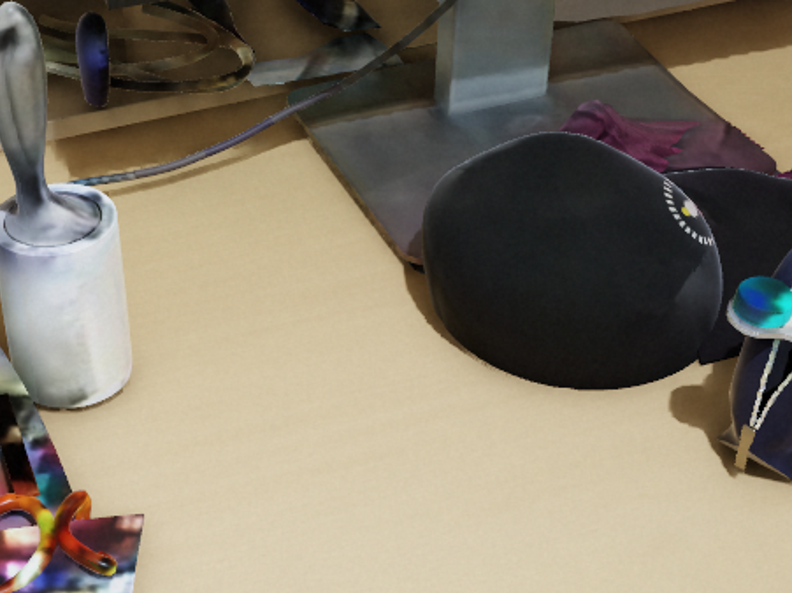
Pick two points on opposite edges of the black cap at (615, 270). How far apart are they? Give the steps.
True size ≈ 13.5 cm
Edges: (590, 391), (639, 161)
Size in the image = √((639 − 590)² + (391 − 161)²) = 235 px
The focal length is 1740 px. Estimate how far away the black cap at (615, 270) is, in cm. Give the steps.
Depth = focal length × true size ÷ size in the image = 1740 × 13.5 ÷ 235 = 100.0 cm
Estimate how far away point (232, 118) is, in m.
1.16
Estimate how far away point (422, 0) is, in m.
1.23
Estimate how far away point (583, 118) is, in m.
1.04
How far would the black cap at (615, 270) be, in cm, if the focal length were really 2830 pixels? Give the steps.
Depth = focal length × true size ÷ size in the image = 2830 × 13.5 ÷ 235 = 162.6 cm
